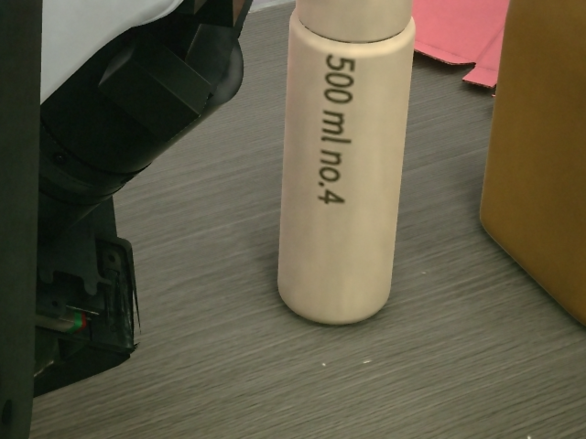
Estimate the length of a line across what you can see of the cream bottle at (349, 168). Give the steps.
True span ≈ 5.8 cm
Edge pixels: (283, 164), (401, 172)
Apparent span = √((401 − 283)² + (172 − 164)²) = 118 px
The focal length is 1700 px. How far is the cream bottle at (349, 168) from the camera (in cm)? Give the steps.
Distance from the camera = focal length × true span / apparent span = 1700 × 5.8 / 118 = 83.6 cm
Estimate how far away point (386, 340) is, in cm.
86.2
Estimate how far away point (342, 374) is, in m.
0.840
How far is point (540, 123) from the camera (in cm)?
85.4
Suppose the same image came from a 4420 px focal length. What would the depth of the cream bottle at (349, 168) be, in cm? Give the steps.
Distance from the camera = focal length × true span / apparent span = 4420 × 5.8 / 118 = 217.3 cm
